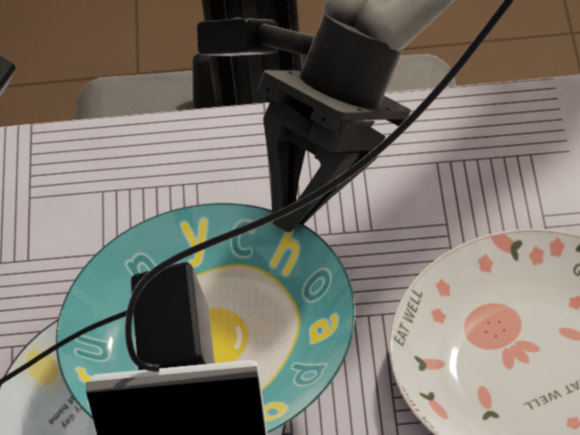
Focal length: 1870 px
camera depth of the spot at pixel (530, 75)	8.3 feet
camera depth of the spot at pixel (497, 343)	4.2 feet
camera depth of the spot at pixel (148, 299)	3.3 feet
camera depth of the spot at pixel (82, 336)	4.1 feet
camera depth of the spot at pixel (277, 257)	4.2 feet
